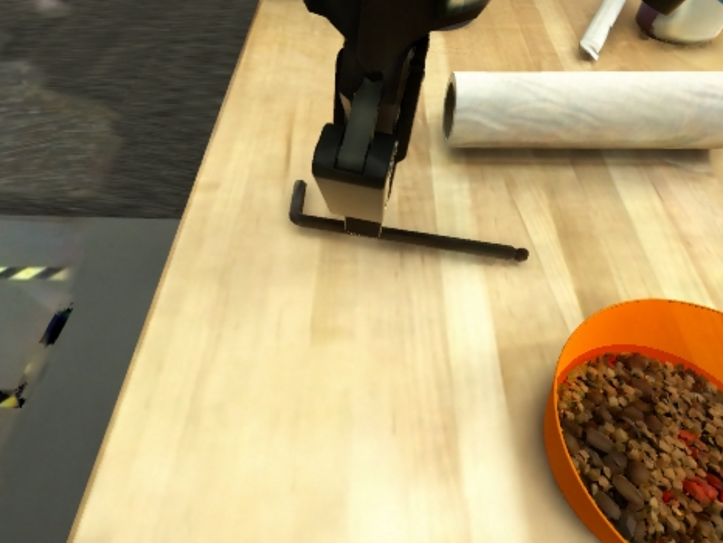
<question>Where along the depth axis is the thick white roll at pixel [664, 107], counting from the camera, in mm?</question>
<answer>around 284 mm</answer>
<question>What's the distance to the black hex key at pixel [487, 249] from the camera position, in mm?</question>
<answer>around 262 mm</answer>
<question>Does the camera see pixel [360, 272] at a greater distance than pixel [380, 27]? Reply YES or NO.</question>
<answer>YES</answer>
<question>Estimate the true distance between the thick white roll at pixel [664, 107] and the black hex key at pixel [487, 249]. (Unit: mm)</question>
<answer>around 160 mm</answer>
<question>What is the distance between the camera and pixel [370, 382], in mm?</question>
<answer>around 224 mm</answer>
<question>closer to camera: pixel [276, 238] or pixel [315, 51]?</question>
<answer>pixel [276, 238]</answer>
